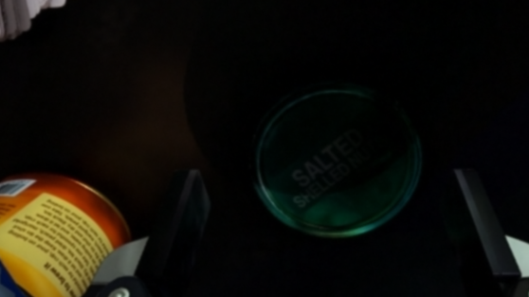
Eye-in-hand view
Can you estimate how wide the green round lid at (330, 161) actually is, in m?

0.086 meters

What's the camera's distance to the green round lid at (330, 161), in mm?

179 millimeters

